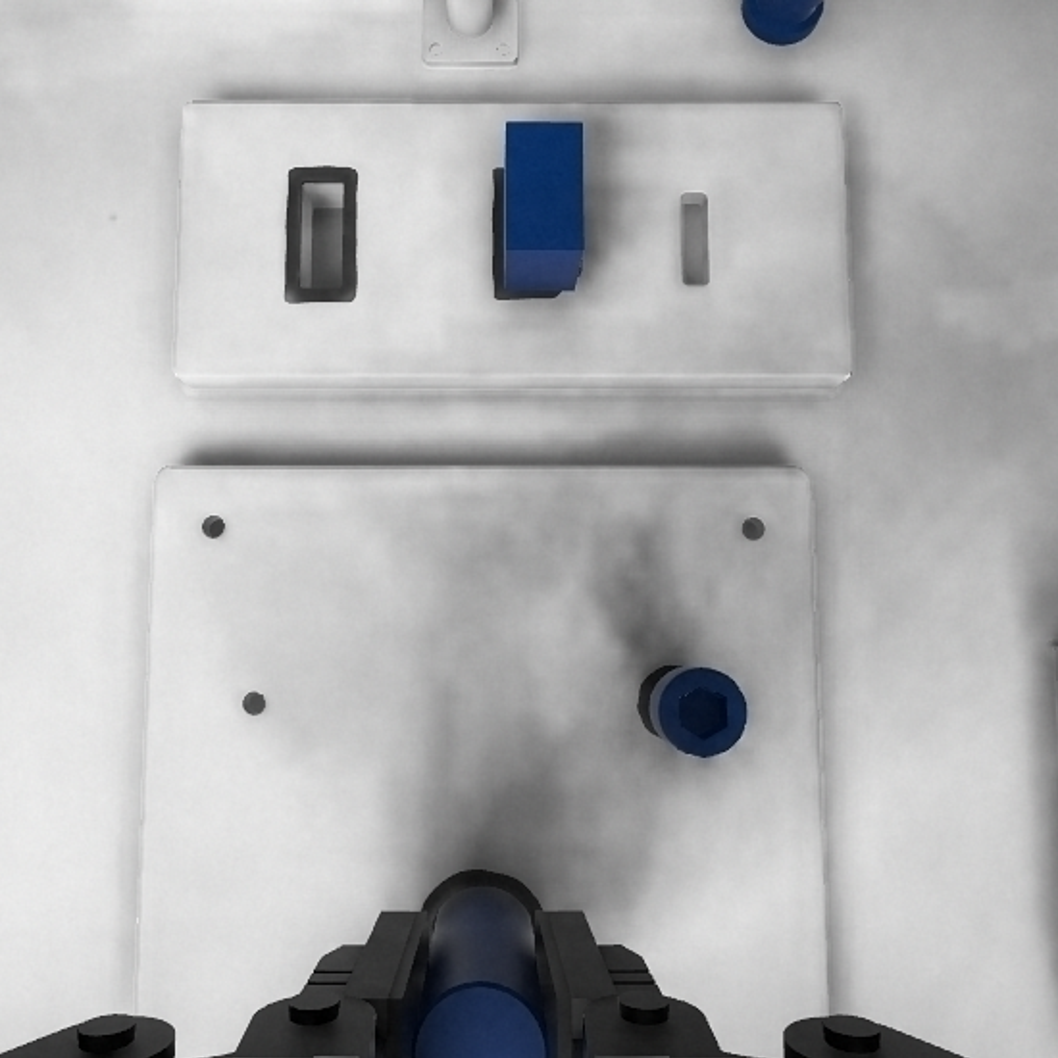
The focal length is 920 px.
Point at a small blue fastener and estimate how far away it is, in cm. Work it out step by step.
Position in the image: (691, 722)
Edges: (650, 711), (748, 711)
Size in the image = 748 - 650 = 98 px
Real size ≈ 1.4 cm
Distance = focal length × real size / size in the image = 920 × 1.4 / 98 = 13.1 cm
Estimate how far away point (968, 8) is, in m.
0.173
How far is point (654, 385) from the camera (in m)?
0.162
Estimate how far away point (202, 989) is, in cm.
14.7
